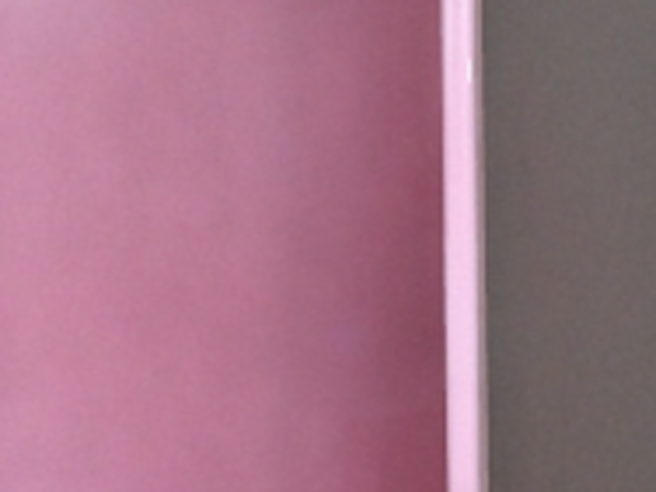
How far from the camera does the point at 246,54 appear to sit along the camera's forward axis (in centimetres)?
26.8

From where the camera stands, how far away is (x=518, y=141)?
0.264 m

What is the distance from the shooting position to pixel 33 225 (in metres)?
0.275

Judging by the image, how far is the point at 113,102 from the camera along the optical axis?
0.272 m

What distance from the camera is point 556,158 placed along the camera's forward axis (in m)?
0.263

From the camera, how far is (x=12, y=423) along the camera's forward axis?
0.908ft

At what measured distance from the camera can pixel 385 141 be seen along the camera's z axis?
264mm

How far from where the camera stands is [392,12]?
0.864ft

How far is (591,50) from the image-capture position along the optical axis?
0.857 feet
